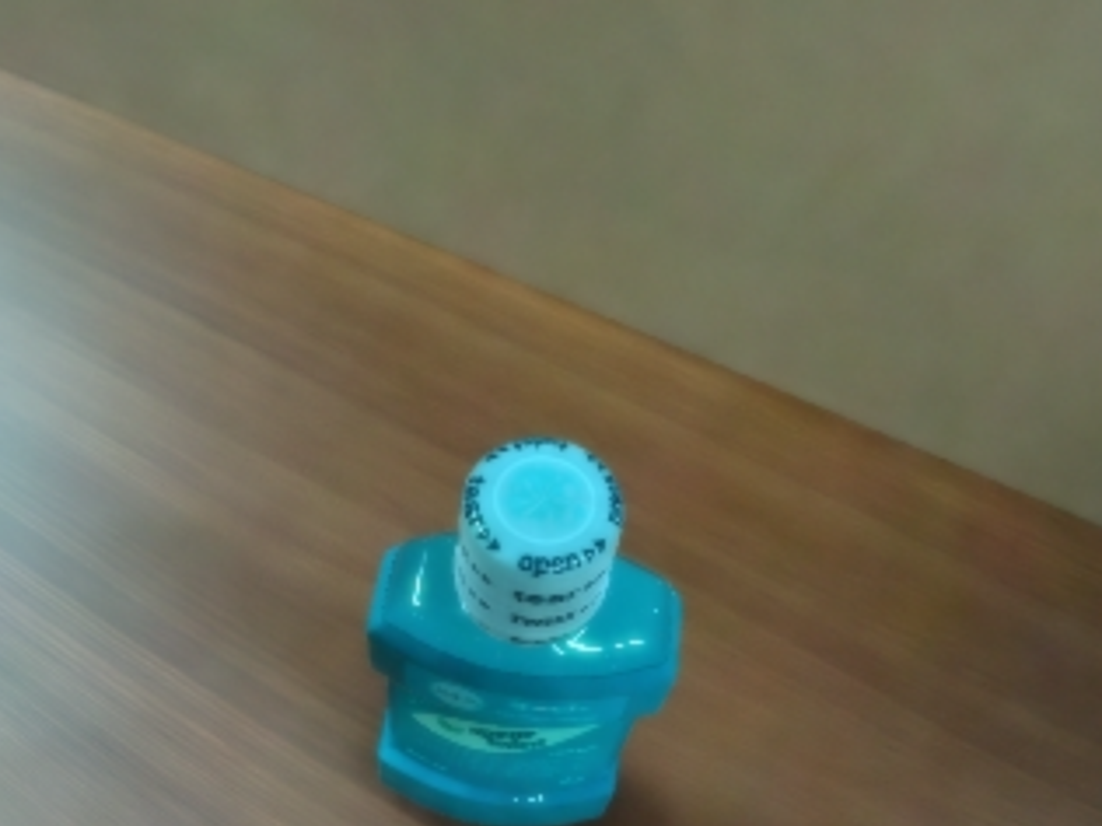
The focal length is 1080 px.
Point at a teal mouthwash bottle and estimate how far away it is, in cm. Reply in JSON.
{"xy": [505, 736], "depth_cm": 26.2}
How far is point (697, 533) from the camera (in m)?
0.40
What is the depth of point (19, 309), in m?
0.47
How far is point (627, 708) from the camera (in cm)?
24.1
